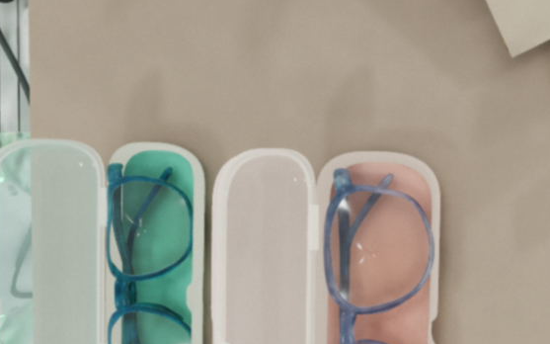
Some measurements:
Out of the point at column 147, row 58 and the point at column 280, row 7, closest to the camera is the point at column 280, row 7.
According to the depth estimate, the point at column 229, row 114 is two hundred ninety-one millimetres from the camera.
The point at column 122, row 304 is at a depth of two hundred ninety-five millimetres.
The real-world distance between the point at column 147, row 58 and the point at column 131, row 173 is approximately sixty-nine millimetres.
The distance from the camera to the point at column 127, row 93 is three hundred twenty-five millimetres.
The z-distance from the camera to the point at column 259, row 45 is two hundred eighty millimetres.
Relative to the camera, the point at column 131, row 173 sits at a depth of three hundred fifteen millimetres.
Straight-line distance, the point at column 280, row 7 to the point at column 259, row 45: twenty-four millimetres.
